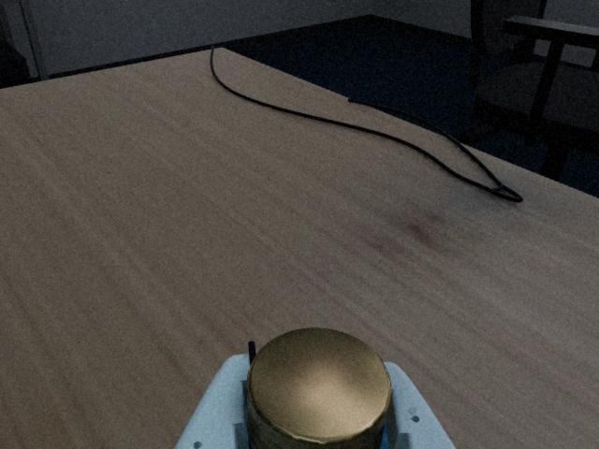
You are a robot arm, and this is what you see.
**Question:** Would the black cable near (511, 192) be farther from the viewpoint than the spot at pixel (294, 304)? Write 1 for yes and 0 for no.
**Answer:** 1

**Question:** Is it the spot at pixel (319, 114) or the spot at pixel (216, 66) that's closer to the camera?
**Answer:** The spot at pixel (319, 114)

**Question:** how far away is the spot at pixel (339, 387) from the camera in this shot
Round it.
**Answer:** 4 in

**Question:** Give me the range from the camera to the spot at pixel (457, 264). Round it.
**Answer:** 15 in

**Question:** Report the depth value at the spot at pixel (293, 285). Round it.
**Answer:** 14 in

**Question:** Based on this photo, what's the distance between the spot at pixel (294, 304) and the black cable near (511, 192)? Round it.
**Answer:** 9 in

